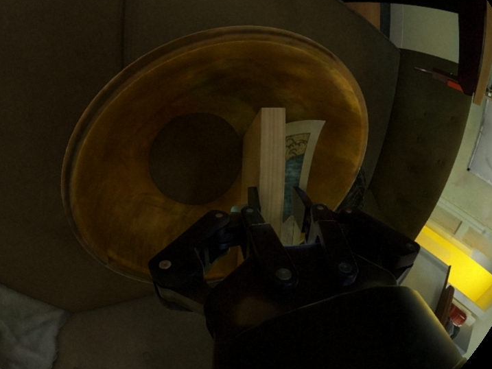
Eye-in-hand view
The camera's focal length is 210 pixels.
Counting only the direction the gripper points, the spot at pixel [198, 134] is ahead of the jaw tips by 9.3 cm.
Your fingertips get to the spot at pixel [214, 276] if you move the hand 5.7 cm to the left, 13.9 cm down and 4.2 cm forward.
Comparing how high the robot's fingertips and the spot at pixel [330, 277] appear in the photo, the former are higher.
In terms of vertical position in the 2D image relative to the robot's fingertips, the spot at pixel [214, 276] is further down.
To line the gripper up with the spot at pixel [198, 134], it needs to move 7.6 cm to the left.
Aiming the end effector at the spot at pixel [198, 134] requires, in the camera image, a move up.
